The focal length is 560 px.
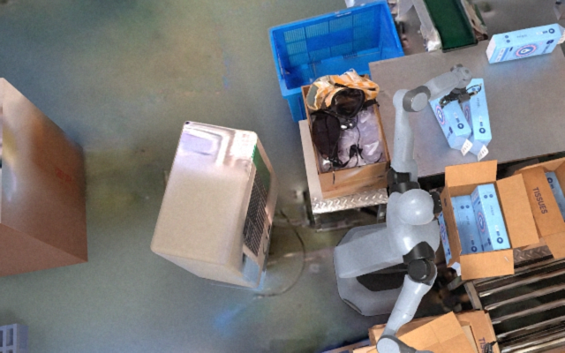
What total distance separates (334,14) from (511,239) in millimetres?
1822

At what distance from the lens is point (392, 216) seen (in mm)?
2356

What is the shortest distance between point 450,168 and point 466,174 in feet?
0.300

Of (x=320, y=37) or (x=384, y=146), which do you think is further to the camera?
(x=320, y=37)

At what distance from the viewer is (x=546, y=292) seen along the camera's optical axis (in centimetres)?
294.4

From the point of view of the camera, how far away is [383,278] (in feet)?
10.617

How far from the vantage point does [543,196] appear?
109.18 inches

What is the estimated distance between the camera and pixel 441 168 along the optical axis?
9.478ft

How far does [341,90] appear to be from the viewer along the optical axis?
9.391 feet

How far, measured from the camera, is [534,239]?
8.689 feet

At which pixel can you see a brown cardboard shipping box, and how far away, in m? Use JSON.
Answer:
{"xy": [478, 175], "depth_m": 2.807}

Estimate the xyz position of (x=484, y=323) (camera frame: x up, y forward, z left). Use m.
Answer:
(-0.717, 2.720, -0.984)

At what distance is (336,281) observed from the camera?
349.4 cm

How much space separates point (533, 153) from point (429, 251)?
3.177 feet

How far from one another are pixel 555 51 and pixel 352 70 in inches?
43.98

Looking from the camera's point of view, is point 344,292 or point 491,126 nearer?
point 491,126

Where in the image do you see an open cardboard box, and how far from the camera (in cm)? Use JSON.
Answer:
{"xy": [377, 175], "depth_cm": 299.3}

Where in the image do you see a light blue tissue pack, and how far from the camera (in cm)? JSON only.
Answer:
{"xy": [468, 225], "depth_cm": 293.5}

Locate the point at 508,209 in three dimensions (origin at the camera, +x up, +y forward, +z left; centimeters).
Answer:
(-16.4, 275.7, -111.5)

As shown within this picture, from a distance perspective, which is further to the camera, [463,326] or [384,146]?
[384,146]

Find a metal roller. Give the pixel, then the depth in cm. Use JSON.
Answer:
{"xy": [520, 282], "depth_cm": 297.7}

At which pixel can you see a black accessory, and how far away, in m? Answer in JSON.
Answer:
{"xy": [327, 137], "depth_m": 2.892}
